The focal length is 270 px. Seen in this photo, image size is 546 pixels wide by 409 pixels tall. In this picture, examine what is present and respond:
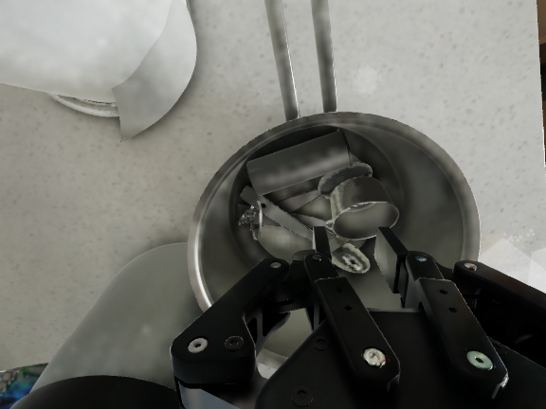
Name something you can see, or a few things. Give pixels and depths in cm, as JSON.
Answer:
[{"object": "metal cylinder", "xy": [319, 163], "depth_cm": 21.1}, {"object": "silver measuring cup", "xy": [376, 209], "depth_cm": 24.1}]

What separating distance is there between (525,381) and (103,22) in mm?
206

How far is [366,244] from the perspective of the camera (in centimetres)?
26.5

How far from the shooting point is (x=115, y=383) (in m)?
0.135

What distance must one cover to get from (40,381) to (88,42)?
18.1 cm

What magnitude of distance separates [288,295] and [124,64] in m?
0.164

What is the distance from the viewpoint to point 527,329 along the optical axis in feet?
0.304

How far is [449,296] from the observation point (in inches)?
3.34

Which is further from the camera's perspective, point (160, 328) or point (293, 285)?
point (160, 328)

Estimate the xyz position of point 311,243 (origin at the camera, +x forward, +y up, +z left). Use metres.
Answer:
(0.266, -0.039, -0.039)

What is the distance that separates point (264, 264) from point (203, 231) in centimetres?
6.0

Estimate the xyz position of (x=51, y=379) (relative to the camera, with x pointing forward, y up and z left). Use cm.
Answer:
(15.1, -9.2, 11.6)

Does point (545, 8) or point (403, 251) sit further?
point (545, 8)

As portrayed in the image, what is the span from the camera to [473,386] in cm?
5.9

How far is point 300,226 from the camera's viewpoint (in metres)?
0.244

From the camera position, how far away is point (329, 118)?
13.4 centimetres

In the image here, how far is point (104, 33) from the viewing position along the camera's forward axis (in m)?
0.139
